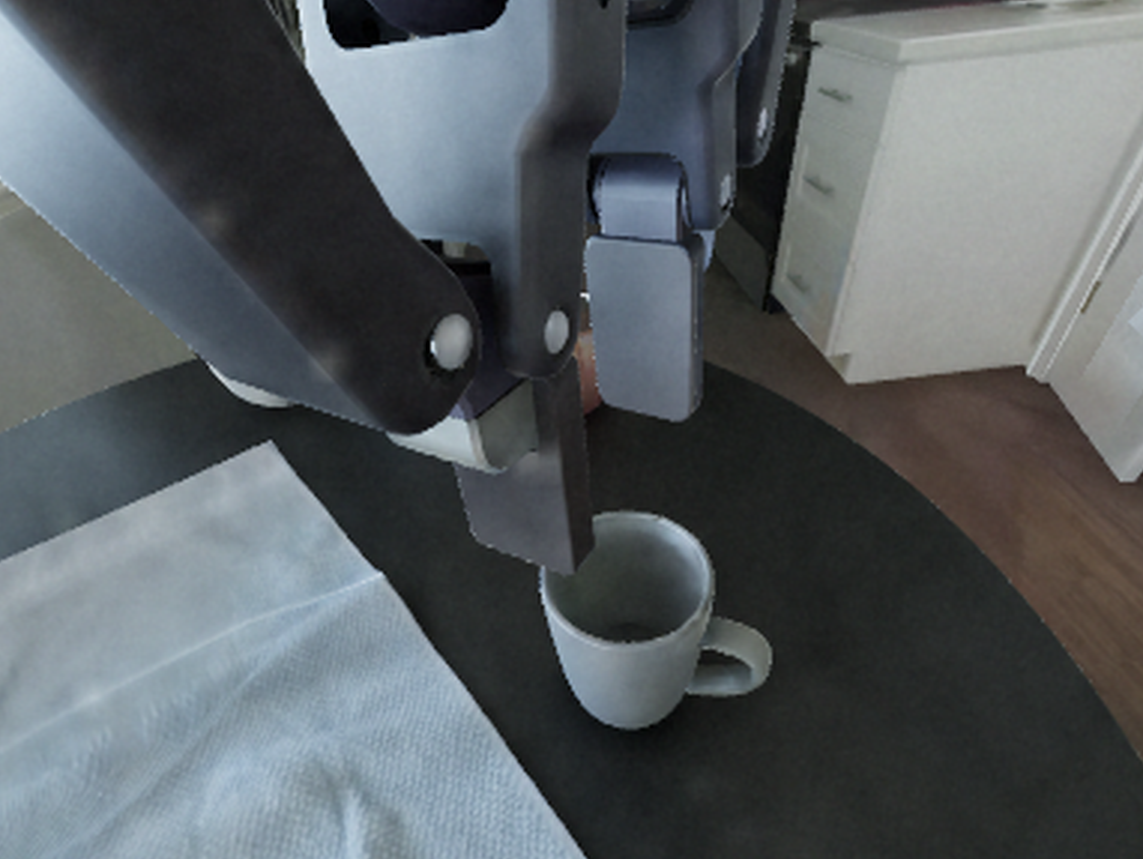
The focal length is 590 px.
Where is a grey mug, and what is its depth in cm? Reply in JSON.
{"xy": [638, 603], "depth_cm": 38.3}
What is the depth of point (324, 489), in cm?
54.1
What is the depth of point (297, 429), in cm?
61.7
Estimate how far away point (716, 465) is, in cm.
52.1
